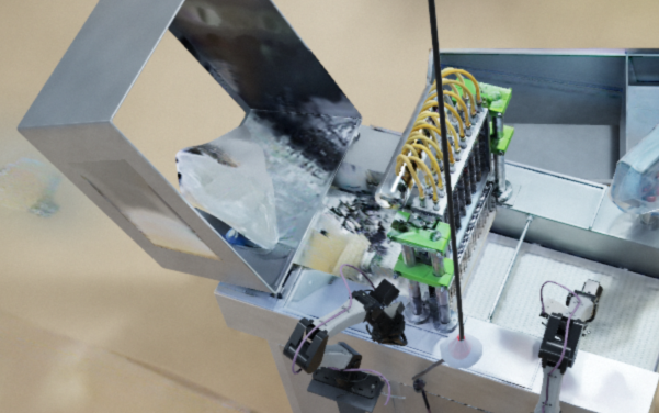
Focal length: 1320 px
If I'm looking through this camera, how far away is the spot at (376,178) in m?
4.42 m
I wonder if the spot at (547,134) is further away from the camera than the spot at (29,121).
Yes
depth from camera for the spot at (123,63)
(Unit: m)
3.77 m
